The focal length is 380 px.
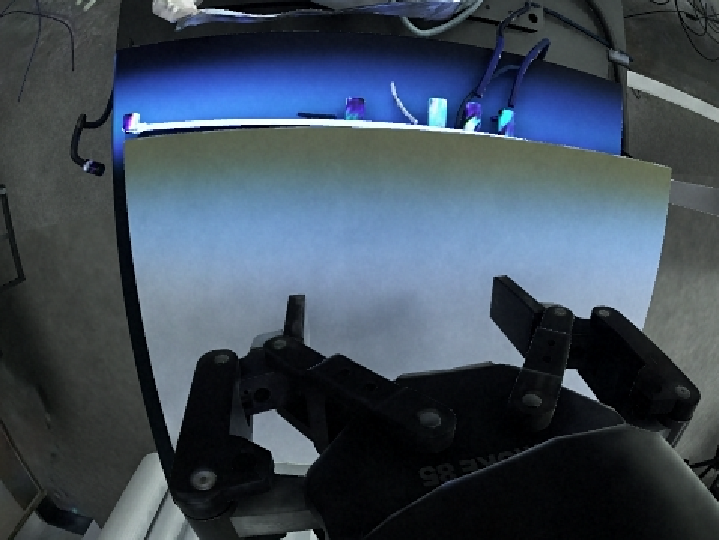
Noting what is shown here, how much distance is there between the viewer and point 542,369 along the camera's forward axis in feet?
0.298

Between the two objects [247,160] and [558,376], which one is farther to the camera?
[247,160]

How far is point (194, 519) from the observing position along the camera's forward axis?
0.061m

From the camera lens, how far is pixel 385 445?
79mm

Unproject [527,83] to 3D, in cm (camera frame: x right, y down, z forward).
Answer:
(13.0, -13.9, 24.5)

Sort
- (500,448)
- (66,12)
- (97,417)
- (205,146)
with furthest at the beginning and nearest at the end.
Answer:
(97,417)
(66,12)
(205,146)
(500,448)

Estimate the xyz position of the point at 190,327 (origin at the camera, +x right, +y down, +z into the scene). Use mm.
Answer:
(-115, 40, 240)

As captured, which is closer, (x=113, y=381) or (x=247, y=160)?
(x=247, y=160)

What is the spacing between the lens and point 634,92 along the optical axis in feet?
3.279

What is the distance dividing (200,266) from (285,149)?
0.092m

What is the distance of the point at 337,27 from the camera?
308mm

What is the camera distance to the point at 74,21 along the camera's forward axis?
84.1cm

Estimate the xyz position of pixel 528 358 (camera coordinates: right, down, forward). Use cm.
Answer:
(4.7, 2.4, 9.5)

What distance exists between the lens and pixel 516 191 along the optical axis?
223mm

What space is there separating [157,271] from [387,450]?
0.686 feet

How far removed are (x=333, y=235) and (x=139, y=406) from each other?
4.903ft

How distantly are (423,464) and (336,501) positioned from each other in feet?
0.066

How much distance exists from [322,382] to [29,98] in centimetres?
157.8

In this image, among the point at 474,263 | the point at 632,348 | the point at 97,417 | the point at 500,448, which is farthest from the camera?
the point at 97,417

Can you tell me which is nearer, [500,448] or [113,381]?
[500,448]

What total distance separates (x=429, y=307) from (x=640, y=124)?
1380mm

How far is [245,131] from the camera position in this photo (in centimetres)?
20.5

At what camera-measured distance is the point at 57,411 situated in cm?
130.2
